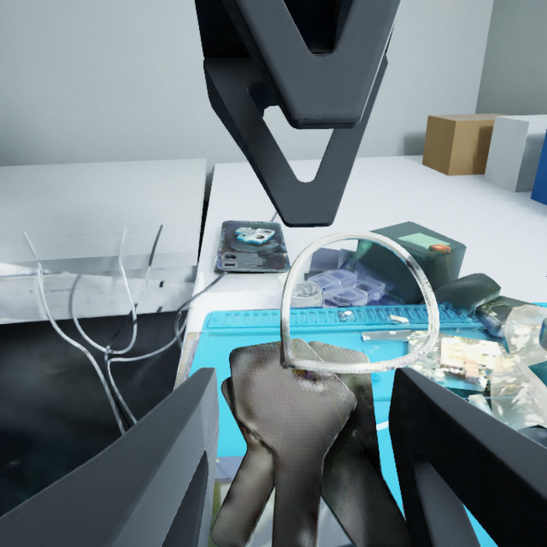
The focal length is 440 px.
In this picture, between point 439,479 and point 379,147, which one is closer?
point 439,479

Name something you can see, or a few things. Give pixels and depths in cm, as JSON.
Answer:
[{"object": "dark phone back cover", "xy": [249, 261], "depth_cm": 44.9}, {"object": "grey strip", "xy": [368, 338], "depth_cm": 26.8}, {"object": "dark curved case", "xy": [455, 297], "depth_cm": 30.1}]

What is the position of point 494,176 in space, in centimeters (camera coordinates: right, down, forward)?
(39.3, -17.3, 77.4)

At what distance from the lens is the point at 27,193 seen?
2.404ft

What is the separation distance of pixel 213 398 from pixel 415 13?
1.086 meters

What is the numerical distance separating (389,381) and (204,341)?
0.115 m

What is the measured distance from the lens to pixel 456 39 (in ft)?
3.179

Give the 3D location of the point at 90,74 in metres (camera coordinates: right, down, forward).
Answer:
(-0.384, -0.417, 0.913)

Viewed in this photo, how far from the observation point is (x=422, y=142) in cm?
105.5

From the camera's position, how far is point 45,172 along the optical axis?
35.29 inches

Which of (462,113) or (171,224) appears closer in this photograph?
(171,224)

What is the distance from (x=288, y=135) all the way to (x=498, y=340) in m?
0.834

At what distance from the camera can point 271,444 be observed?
81 mm

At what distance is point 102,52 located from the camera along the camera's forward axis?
899 mm

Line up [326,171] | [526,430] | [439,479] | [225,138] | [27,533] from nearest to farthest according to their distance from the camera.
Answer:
[27,533] < [439,479] < [326,171] < [526,430] < [225,138]

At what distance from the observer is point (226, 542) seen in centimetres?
7.7

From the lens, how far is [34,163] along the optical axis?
97.2cm
